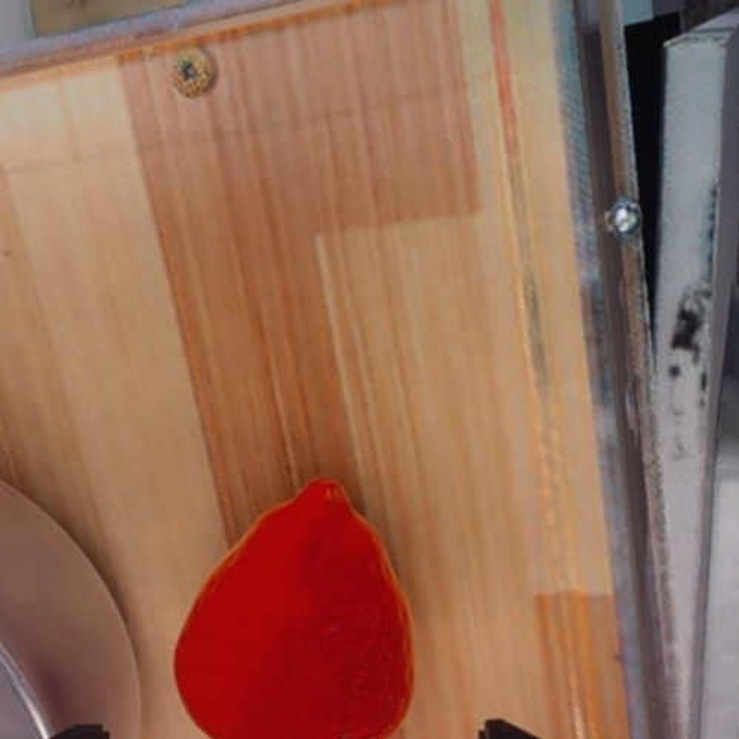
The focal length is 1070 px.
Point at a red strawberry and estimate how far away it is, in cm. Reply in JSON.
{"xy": [335, 673], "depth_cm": 17.1}
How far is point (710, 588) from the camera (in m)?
0.29
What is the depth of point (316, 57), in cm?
17.2
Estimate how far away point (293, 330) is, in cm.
19.0
